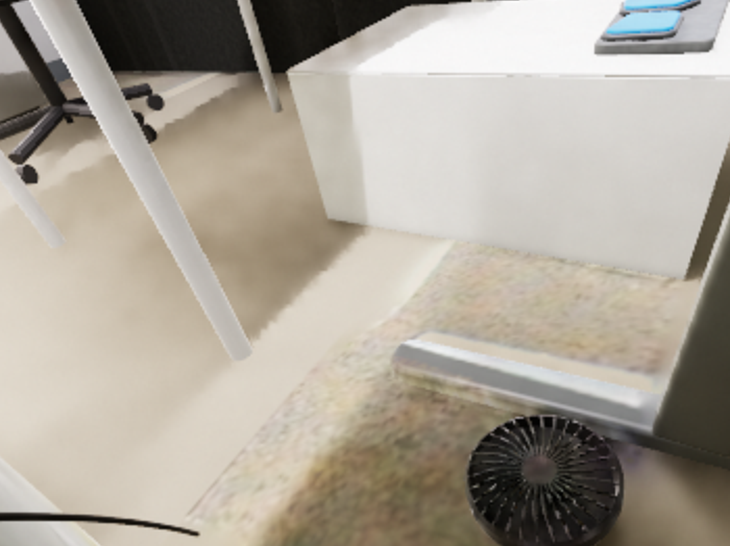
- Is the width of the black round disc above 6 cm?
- Yep
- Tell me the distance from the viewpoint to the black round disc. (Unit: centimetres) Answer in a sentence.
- From the look of it, the black round disc is 48.2 cm from the camera.
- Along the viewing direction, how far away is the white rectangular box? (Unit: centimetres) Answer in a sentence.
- The camera sees the white rectangular box at a depth of 68.8 cm.
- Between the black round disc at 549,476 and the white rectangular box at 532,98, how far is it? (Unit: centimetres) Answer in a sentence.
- The Euclidean distance from the white rectangular box at 532,98 to the black round disc at 549,476 measures 52.5 cm.
